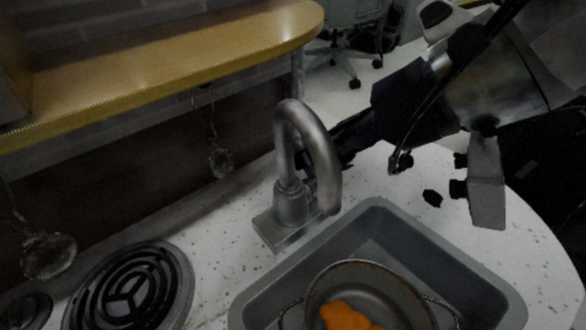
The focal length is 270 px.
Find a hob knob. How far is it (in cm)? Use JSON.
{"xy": [28, 307], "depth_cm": 28.6}
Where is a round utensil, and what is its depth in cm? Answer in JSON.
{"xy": [45, 266], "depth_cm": 26.1}
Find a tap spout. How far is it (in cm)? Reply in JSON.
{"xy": [287, 108], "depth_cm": 21.6}
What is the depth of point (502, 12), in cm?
11.1
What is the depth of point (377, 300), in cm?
33.3
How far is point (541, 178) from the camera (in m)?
0.810
